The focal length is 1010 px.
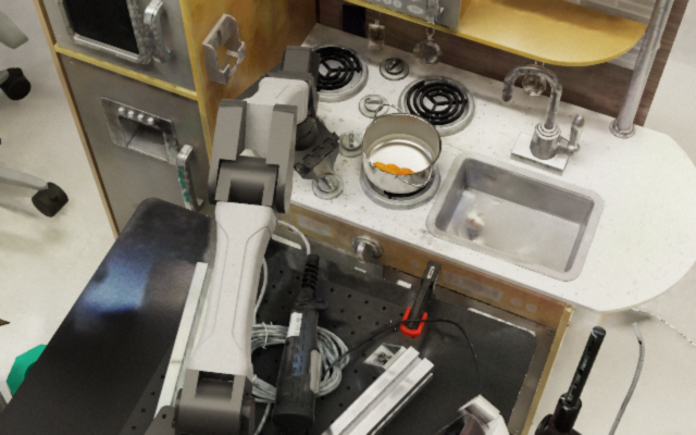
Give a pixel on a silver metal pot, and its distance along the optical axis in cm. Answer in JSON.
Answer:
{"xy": [413, 145], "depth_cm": 168.2}

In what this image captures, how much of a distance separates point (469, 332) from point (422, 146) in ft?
1.403

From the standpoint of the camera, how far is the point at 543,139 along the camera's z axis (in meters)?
1.634

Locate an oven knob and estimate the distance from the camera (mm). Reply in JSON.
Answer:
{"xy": [364, 252], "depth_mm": 1639}

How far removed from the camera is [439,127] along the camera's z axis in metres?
1.718

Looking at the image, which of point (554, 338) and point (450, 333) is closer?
point (450, 333)

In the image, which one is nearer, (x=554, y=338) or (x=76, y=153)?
(x=554, y=338)

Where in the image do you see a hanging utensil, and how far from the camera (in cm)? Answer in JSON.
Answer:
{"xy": [424, 50], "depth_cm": 173.2}

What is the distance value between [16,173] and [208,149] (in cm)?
82.3

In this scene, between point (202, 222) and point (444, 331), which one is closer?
point (444, 331)

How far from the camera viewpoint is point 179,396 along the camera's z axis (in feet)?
3.612

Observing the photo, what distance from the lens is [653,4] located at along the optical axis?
4.918ft

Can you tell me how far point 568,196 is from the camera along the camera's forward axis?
1664 mm

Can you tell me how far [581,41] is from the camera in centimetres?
151.2

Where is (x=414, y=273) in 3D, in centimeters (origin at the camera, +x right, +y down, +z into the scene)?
(11.0, 9.2, 167.0)

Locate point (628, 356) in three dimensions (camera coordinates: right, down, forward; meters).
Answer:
(0.584, 0.289, 2.114)

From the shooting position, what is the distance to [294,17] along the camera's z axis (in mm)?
1767

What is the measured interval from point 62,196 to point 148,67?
85.4cm

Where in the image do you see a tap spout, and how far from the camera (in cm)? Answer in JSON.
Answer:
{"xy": [557, 89], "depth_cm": 156.0}

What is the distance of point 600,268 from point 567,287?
0.219ft

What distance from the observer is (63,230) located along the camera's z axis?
2302 millimetres
